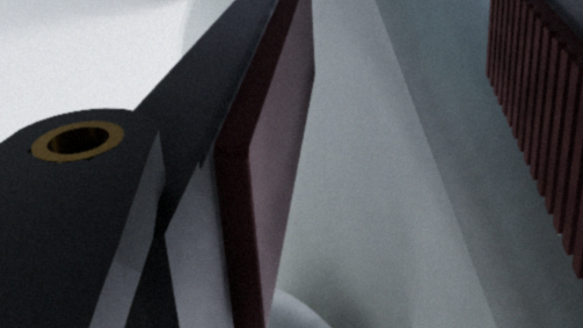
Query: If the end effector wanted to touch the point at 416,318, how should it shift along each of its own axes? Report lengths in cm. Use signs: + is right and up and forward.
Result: [0.7, -7.6, 0.8]
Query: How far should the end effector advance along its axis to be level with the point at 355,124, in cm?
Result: 4.2
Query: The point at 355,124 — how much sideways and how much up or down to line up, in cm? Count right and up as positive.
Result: [-0.8, -4.2]
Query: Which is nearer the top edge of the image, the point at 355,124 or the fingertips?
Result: the fingertips
